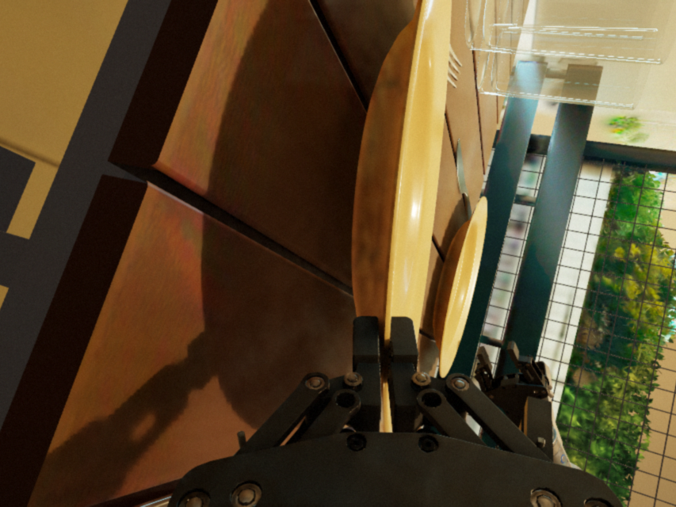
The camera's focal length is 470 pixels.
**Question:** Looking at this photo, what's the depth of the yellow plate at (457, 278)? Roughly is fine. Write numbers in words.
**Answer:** sixty-four centimetres

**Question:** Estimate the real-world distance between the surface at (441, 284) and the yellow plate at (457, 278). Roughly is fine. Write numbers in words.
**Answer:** thirteen centimetres

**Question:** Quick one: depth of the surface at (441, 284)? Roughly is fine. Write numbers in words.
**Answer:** fifty-two centimetres

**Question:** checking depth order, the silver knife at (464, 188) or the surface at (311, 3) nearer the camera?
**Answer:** the surface at (311, 3)

